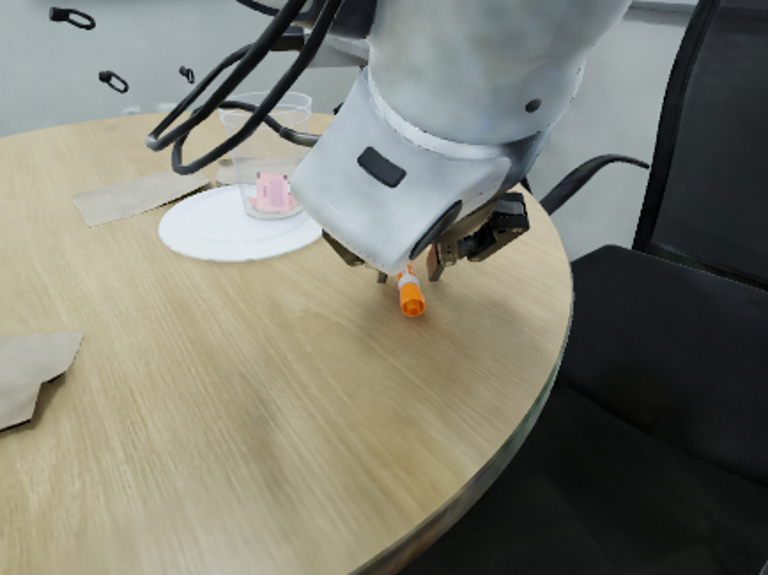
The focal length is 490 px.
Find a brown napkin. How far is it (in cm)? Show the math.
Position in the image: (142, 193)
Endpoints: (79, 211), (210, 178)
Size in the image = sqrt((210 - 79)^2 + (211 - 178)^2) = 135 px
Physical size ≈ 15.6 cm
Distance from the camera = focal length * physical size / size in the image = 490 * 15.6 / 135 = 56.6 cm
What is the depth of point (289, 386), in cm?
32.8
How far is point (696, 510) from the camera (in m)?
1.007
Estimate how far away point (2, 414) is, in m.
0.307
